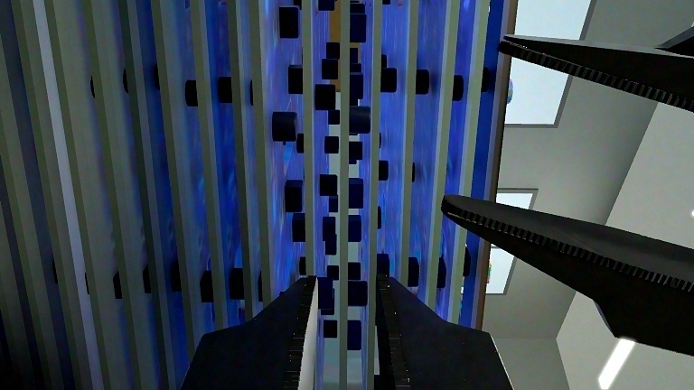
<question>Need to align with the spot at (x=281, y=27): what's my horizontal and vertical correction?</question>
<answer>0.5 inches left / 1.8 inches up.</answer>
<question>Need to align with the blue panel located at (x=358, y=294): what's my horizontal and vertical correction?</question>
<answer>0.1 inches right / 0.4 inches down.</answer>
<question>Need to align with the spot at (x=287, y=64): what's my horizontal and vertical correction?</question>
<answer>0.5 inches left / 1.5 inches up.</answer>
<question>Need to align with the spot at (x=40, y=159): what's my horizontal and vertical correction?</question>
<answer>2.5 inches left / 0.8 inches up.</answer>
<question>Going 0.55 inches along the direction the fingers point: short of the spot at (x=281, y=27) still?</question>
<answer>Yes.</answer>
<question>Looking down the gripper's axis, how far ahead of the tips is the blue panel located at (x=358, y=294)?</question>
<answer>0.6 inches.</answer>
